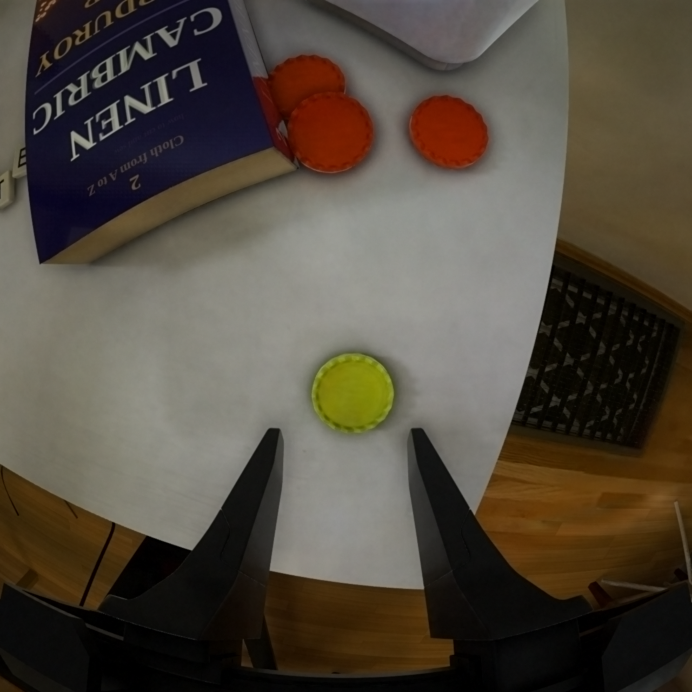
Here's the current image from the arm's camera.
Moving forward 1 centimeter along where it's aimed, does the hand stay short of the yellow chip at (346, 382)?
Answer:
Yep.
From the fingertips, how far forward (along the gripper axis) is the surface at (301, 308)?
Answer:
4 centimeters.
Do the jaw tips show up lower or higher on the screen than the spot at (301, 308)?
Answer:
Lower.
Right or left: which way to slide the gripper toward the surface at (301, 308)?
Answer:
Left.
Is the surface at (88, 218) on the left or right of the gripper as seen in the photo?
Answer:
Left.
